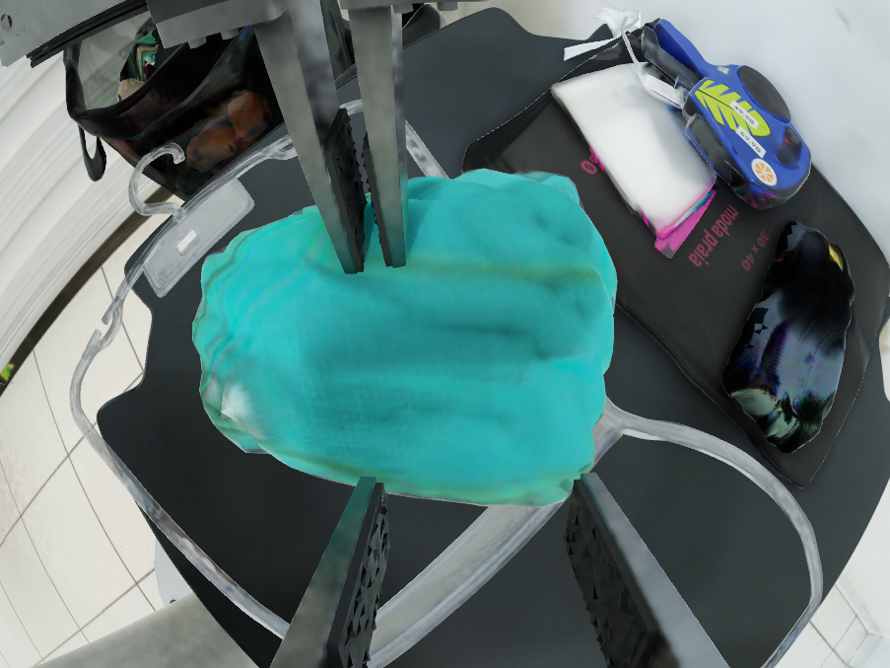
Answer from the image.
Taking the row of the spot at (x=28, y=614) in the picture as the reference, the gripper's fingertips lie above it.
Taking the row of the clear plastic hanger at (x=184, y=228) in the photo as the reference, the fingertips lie below it.
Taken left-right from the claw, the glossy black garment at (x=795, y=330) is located 260 millimeters to the right.
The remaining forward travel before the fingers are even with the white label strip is 252 millimeters.
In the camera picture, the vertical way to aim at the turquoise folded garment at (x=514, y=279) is up.
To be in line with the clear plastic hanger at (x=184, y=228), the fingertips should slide 235 millimeters to the left.
